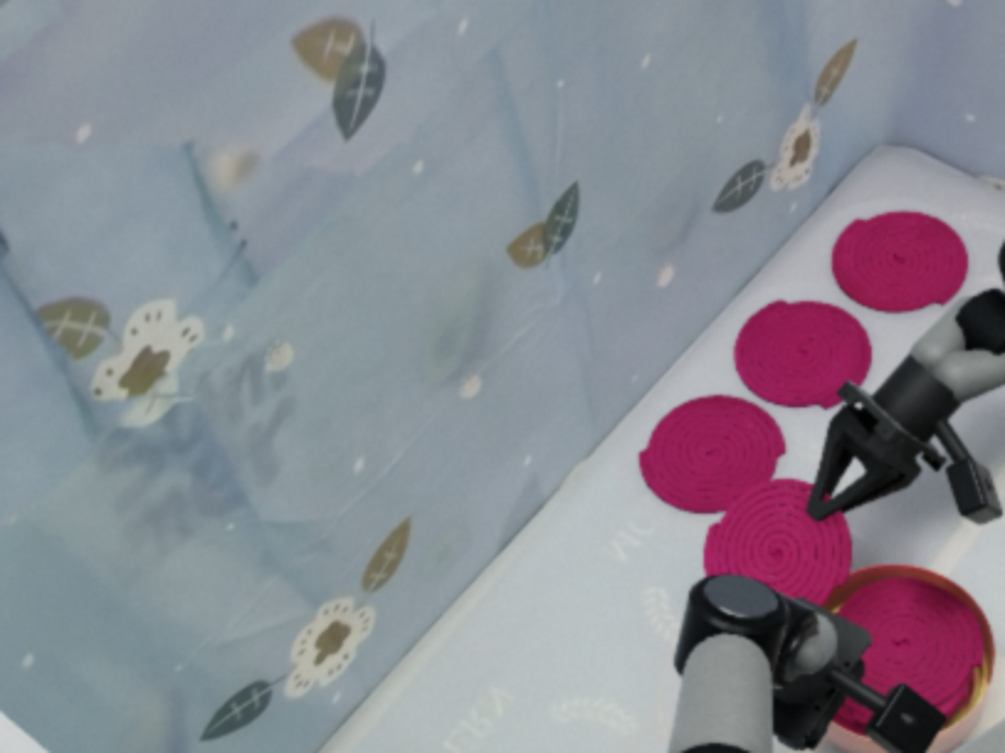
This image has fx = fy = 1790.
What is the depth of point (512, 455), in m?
1.491
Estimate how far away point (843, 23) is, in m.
1.588
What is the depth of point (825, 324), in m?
1.649
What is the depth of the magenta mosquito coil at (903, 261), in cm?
165.7
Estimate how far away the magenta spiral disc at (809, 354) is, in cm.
163.4
